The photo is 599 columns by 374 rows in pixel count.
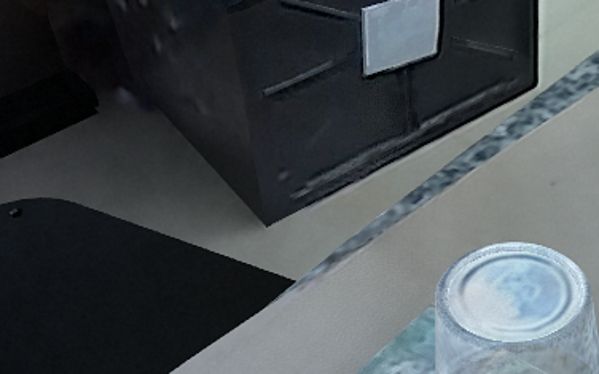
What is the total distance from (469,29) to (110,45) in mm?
623

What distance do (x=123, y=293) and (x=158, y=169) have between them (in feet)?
2.181

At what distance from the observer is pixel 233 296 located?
0.909 m

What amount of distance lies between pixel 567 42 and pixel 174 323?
96.7 centimetres

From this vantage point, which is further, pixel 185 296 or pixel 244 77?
pixel 244 77

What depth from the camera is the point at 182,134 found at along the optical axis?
163.8cm

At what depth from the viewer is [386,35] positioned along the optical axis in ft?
4.626

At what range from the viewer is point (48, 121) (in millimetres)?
1667

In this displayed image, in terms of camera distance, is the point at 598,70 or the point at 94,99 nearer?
the point at 598,70

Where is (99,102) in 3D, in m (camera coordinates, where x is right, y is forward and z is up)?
(-0.291, 1.731, 0.122)

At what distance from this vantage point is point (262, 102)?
137.5 cm

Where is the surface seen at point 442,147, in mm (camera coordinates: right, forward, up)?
(184, 1534, 51)

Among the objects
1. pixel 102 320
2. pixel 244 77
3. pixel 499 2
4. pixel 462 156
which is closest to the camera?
pixel 462 156

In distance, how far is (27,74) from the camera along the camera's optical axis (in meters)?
1.741

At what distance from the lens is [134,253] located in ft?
3.169

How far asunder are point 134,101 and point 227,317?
0.878 m

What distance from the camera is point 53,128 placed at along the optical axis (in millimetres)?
1683
